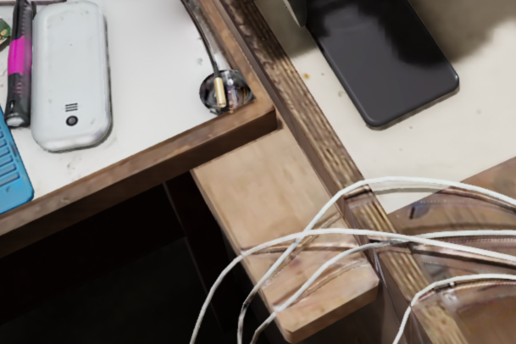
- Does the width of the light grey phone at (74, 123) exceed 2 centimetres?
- yes
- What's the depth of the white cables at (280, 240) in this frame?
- 52.4 centimetres
